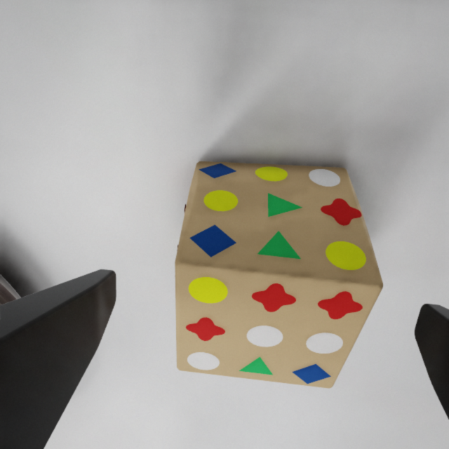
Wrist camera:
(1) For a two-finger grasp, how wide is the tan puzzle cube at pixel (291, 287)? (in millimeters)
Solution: 55 mm.
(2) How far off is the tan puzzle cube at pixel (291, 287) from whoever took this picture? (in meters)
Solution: 0.104 m.
